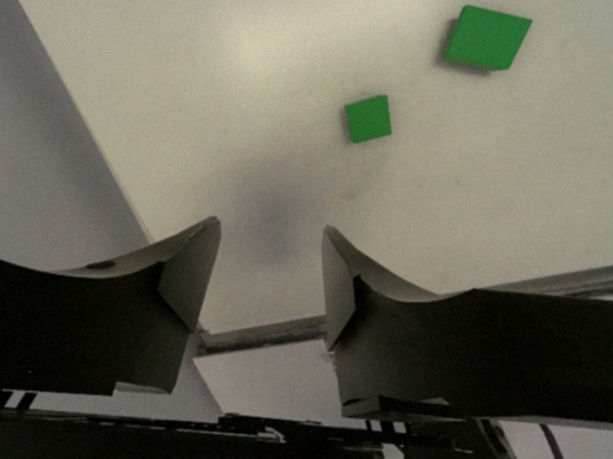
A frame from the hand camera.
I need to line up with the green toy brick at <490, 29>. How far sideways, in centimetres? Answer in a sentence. To line the gripper up with the green toy brick at <490, 29>, it needs to move 15 centimetres right.
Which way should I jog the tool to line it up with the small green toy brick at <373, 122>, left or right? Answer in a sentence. Relative to my fingers, the small green toy brick at <373, 122> is on my right.
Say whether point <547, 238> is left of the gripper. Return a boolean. false
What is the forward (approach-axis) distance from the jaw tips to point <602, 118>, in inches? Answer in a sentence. Measured along the approach axis, the fingertips are short of point <602, 118> by 5 inches.
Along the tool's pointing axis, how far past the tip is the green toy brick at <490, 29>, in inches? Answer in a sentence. Along the tool axis, the green toy brick at <490, 29> sits beyond the tool tip by 6 inches.
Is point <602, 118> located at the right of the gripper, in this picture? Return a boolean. true
